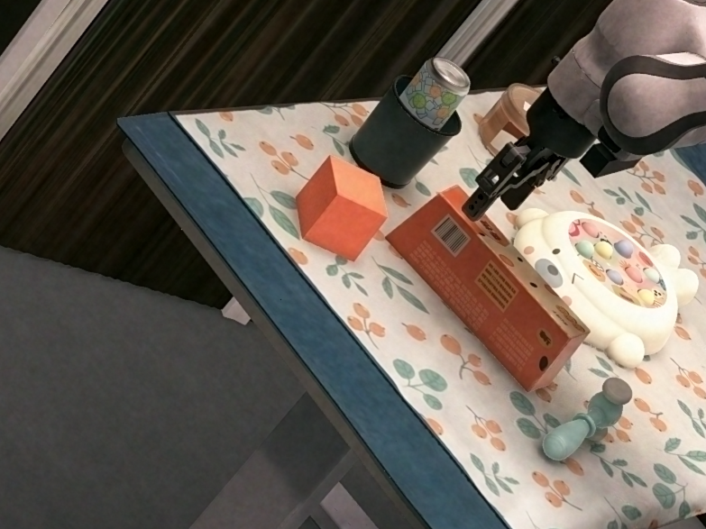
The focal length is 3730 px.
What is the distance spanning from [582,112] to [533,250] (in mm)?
321

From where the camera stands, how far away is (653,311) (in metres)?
4.161

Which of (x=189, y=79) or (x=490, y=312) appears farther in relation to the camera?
(x=189, y=79)

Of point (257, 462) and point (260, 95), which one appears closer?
point (257, 462)

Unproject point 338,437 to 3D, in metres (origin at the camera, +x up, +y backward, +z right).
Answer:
(-0.183, -3.952, -0.015)

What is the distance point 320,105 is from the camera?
414.1 cm

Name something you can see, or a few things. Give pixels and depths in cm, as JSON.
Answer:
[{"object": "long orange food box", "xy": [520, 304], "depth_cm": 394.4}, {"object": "dark cylindrical container", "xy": [377, 140], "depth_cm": 407.3}, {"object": "teal toy hammer", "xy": [554, 446], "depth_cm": 386.8}, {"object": "orange cube block", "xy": [335, 200], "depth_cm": 387.9}]

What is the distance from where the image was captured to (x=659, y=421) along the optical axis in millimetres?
4090

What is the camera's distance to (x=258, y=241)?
3.851 metres

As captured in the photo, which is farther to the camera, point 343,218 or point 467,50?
point 467,50

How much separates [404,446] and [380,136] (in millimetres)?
464

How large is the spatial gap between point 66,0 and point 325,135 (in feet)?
2.088

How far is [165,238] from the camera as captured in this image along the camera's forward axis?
5.016 m

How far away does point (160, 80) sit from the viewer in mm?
4802

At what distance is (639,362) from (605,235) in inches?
6.62

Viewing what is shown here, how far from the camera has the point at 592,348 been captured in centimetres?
412.1

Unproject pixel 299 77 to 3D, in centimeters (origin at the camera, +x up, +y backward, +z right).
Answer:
(24.5, -487.3, -6.9)

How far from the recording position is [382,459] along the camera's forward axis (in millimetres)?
3693
